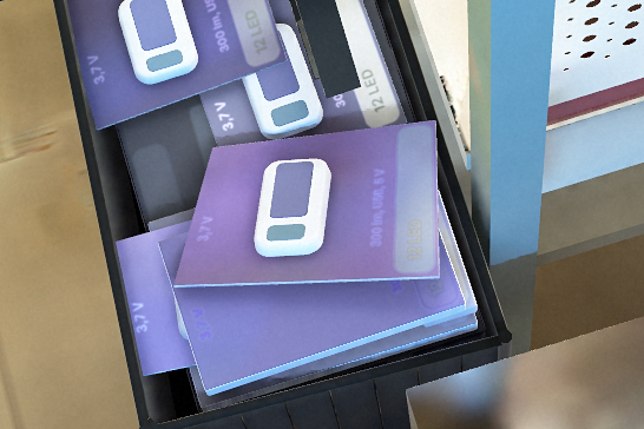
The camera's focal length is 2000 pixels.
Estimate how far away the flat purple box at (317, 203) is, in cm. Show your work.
True size ≈ 18.7 cm
Endpoints: (195, 208), (437, 199)
Size in the image = √((437 - 195)² + (208 - 199)²) = 242 px
Distance = focal length · true size / size in the image = 2000 · 18.7 / 242 = 154.5 cm
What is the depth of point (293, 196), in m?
1.498
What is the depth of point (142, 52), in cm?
157.8
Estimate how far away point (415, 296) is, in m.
1.489
